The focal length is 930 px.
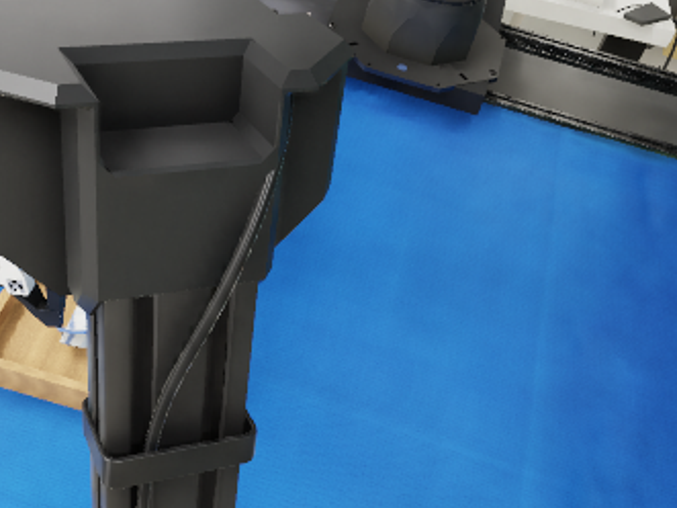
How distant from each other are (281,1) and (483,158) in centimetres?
35.3

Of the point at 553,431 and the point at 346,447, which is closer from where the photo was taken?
the point at 346,447

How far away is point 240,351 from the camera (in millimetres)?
238

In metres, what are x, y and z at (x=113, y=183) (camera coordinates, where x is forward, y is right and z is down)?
(0.199, -0.049, -0.015)

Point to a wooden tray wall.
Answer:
(70, 390)

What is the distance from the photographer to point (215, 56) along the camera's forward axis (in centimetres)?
22.2

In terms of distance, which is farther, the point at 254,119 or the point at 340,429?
the point at 340,429

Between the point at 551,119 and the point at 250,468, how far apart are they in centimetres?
61.0

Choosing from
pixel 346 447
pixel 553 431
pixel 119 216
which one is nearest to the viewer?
pixel 119 216

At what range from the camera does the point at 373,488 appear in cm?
70.6

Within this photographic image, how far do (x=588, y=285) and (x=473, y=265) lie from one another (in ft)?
0.376

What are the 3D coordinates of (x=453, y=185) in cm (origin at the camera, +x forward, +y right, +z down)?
(101.4, 11.7, -6.9)

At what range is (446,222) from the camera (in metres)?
0.967

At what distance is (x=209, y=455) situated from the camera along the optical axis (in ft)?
0.796

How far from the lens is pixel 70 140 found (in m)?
0.201

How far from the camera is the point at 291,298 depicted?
0.837 meters

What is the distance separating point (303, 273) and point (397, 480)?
229 millimetres

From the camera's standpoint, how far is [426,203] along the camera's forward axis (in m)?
0.981
